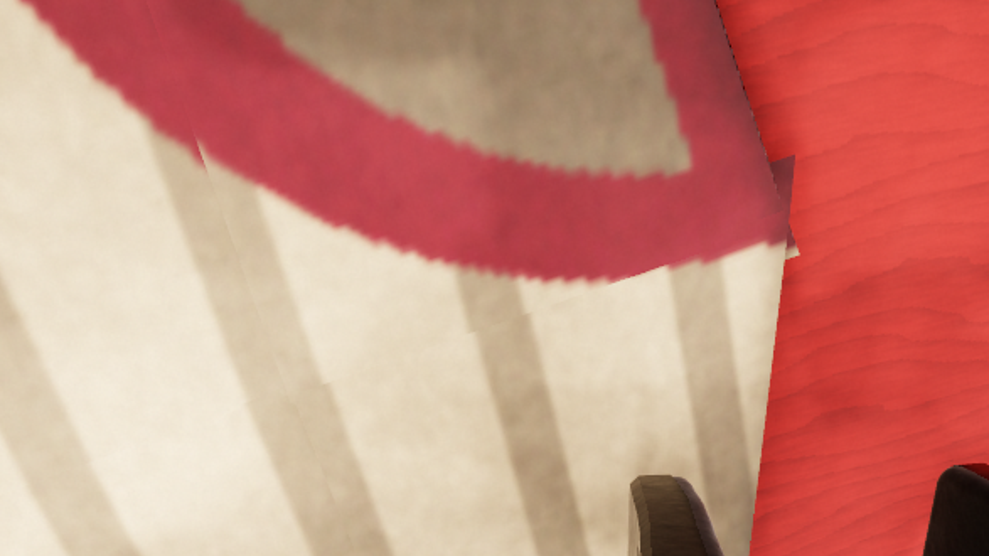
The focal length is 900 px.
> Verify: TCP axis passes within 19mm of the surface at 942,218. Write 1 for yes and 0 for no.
0
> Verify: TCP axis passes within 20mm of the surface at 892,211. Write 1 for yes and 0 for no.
0
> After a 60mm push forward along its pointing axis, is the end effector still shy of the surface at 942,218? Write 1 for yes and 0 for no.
0
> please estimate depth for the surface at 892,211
roughly 126mm
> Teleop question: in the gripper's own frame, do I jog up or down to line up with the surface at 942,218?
up
